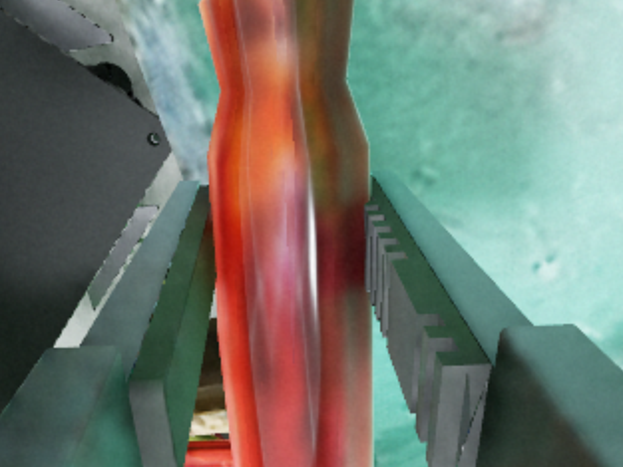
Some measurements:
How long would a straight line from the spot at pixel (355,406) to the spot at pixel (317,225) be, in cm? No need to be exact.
3cm
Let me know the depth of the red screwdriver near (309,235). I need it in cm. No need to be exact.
7cm
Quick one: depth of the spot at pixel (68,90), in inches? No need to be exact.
19in
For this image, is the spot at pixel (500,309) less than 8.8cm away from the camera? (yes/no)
yes
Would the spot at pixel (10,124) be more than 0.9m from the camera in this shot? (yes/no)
no
